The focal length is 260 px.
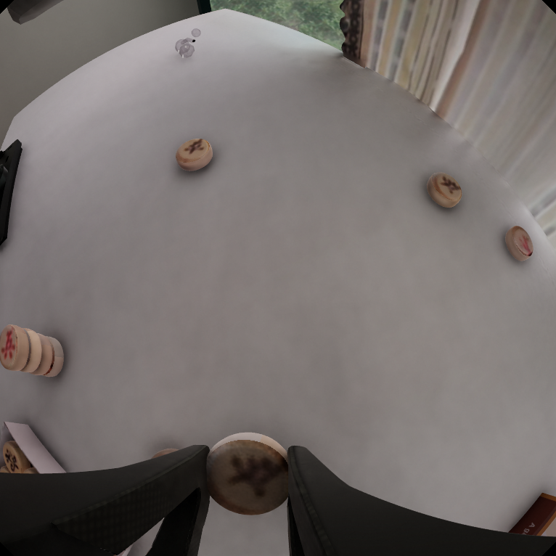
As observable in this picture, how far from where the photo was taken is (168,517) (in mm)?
42

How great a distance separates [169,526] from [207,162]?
0.192 metres

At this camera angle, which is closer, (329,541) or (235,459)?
(329,541)

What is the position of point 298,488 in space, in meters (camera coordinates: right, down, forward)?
(0.003, 0.035, 0.034)

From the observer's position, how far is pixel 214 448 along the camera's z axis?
0.204ft

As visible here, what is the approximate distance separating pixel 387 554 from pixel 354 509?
0.012m

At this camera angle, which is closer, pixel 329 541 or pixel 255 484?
pixel 329 541

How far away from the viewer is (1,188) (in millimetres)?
167

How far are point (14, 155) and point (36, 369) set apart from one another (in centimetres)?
30.2

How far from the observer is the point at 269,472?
0.059 meters

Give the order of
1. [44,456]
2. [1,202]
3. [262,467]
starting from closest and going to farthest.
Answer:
[262,467], [44,456], [1,202]

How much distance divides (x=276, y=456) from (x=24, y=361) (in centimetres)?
14.3

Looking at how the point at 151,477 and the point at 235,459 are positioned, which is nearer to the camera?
the point at 151,477

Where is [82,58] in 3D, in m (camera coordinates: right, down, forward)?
(-0.928, -1.042, 0.689)

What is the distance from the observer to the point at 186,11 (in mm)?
768

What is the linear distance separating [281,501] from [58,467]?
0.160 meters

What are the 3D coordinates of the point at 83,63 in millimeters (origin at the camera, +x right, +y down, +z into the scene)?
(-932, -1029, 716)

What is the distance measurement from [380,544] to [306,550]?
0.046 ft

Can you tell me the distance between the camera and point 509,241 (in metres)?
0.139

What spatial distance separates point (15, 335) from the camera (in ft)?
0.296

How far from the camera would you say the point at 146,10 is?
26.08 inches

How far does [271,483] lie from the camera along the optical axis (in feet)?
0.188

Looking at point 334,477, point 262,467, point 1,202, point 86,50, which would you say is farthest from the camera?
point 86,50
